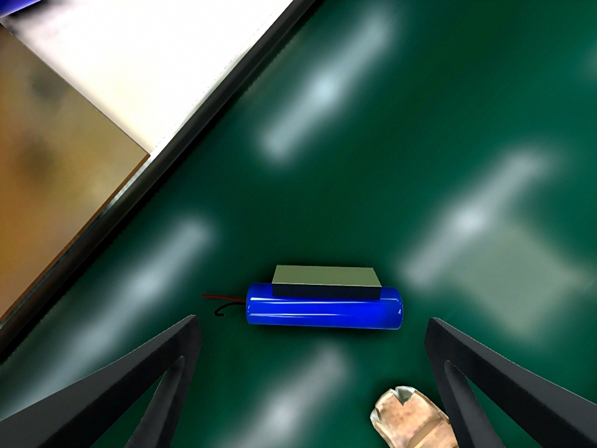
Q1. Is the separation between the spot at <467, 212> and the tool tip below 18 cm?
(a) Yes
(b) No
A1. (a) Yes

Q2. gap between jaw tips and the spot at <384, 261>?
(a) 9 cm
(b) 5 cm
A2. (b) 5 cm

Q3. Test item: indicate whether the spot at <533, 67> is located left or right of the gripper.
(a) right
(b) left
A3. (a) right

